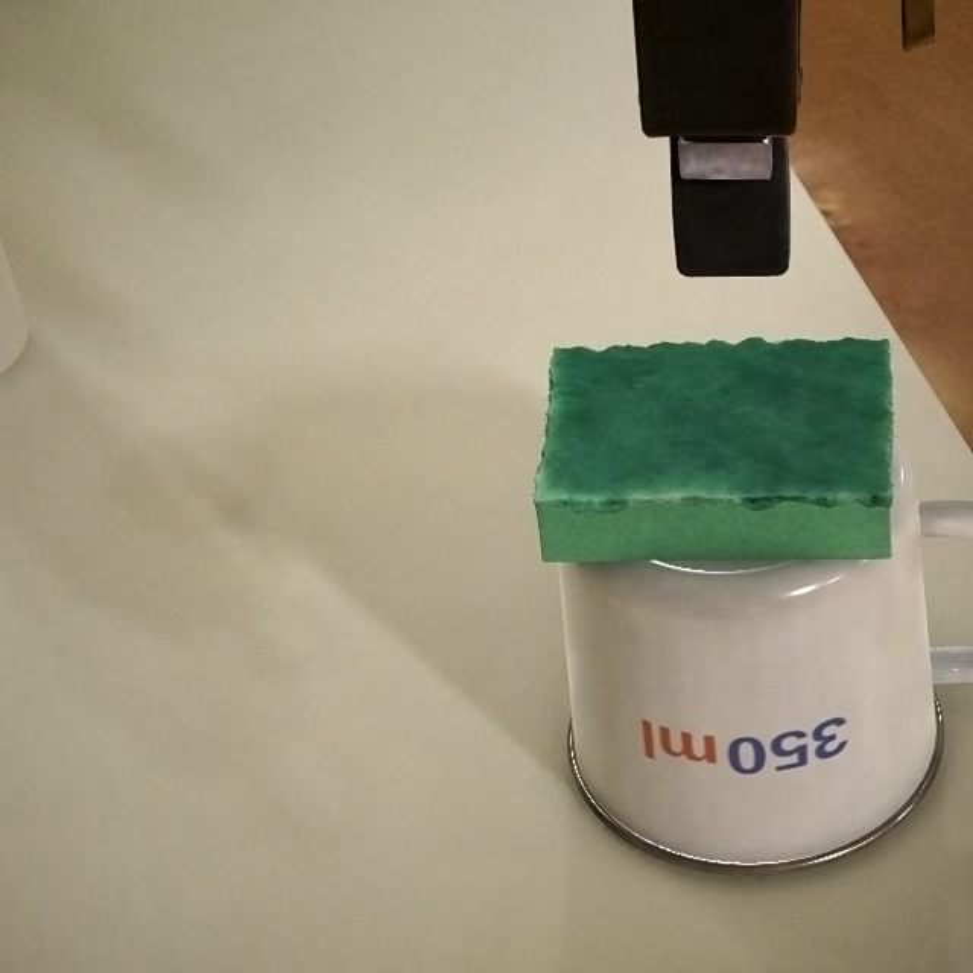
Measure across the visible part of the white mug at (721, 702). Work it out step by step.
True span ≈ 10.1 cm
Opposite edges: (568, 760), (927, 625)
Span in pixels = sqrt((927 - 568)^2 + (760 - 625)^2) = 384 px
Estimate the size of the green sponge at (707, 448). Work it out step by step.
True span ≈ 8.1 cm
Opposite edges: (541, 450), (892, 446)
Span in pixels = sqrt((892 - 541)^2 + (450 - 446)^2) = 351 px
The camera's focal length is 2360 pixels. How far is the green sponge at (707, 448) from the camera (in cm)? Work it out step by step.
Depth = focal length * true span / span in pixels = 2360 * 8.1 / 351 = 54.5 cm
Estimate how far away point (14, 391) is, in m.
0.786
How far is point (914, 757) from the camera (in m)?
0.587
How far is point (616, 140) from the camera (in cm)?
86.0
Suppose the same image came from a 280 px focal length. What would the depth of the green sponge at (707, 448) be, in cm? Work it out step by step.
Depth = focal length * true span / span in pixels = 280 * 8.1 / 351 = 6.5 cm
